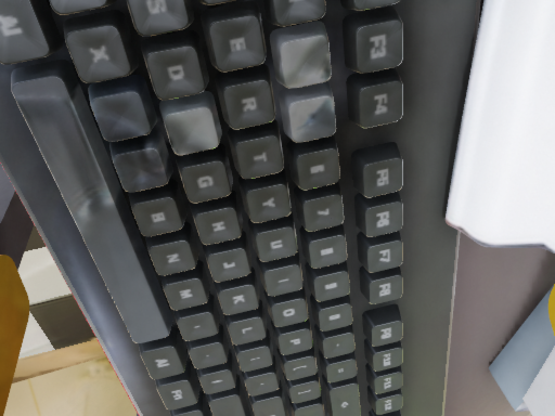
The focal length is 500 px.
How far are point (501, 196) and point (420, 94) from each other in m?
0.047

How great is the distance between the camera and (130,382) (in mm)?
239

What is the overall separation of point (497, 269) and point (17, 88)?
0.771 ft

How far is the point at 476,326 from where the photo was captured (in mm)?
291

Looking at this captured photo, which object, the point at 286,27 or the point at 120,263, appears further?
the point at 120,263

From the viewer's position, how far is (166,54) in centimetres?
14.4

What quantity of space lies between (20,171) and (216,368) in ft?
0.391

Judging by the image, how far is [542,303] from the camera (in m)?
0.283

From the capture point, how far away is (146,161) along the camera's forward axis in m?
0.163

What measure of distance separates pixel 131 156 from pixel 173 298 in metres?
0.064

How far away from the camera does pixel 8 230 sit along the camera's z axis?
44.7 cm

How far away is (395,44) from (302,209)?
6.5 cm

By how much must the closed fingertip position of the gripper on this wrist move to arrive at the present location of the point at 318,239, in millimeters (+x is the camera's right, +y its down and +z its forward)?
(13, 1, 103)

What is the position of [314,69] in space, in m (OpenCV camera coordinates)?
(0.012, -0.043, 0.155)

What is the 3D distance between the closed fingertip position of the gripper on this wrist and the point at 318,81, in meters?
0.084

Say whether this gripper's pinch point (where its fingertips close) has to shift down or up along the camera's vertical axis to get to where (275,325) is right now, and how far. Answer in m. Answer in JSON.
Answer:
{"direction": "down", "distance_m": 0.039}

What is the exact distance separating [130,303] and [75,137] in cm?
7.2

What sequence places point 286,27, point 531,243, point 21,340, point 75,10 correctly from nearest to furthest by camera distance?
1. point 21,340
2. point 75,10
3. point 286,27
4. point 531,243

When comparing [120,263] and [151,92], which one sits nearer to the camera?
[151,92]

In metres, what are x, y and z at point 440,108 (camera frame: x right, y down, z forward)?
(0.058, -0.035, 0.180)

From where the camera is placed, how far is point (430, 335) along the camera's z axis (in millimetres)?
254

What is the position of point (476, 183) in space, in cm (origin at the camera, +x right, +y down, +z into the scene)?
(7.4, -0.9, 18.6)

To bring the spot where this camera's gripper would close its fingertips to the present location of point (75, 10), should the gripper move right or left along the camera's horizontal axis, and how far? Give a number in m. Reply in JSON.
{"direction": "left", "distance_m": 0.056}

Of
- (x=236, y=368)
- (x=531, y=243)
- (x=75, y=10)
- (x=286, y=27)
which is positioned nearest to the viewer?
(x=75, y=10)

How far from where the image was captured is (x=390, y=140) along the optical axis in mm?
185

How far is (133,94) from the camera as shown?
0.149m
